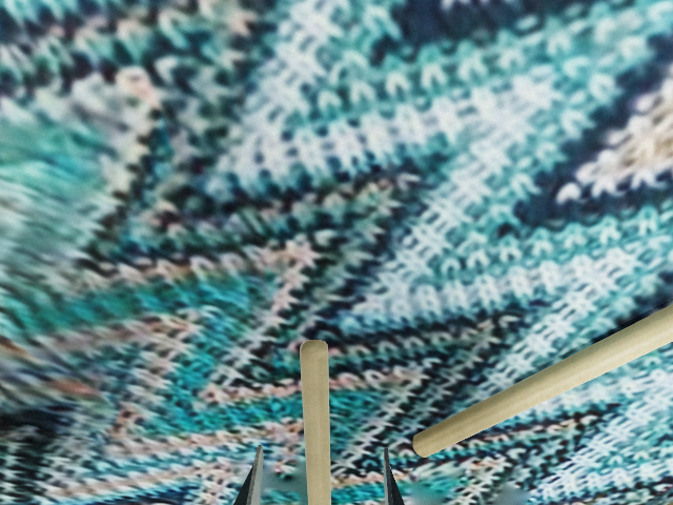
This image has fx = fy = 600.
* **Euclidean point 417,444–the chopstick located at 314,397:** 3.2 centimetres.
* **camera range to the chopstick located at 314,397:** 13.6 centimetres.
* **Euclidean distance point 553,387 to point 498,396:** 1.3 centimetres.
* **sensor-to-point 639,324 distance:** 12.7 centimetres.
* **camera-to-point 551,381 distance:** 13.4 centimetres.
* **shallower of point 388,491 and point 432,431:** Point 388,491.
* **Distance (point 551,381, point 639,324):** 2.2 centimetres.
* **true distance point 388,491 to point 432,431:** 4.0 centimetres.
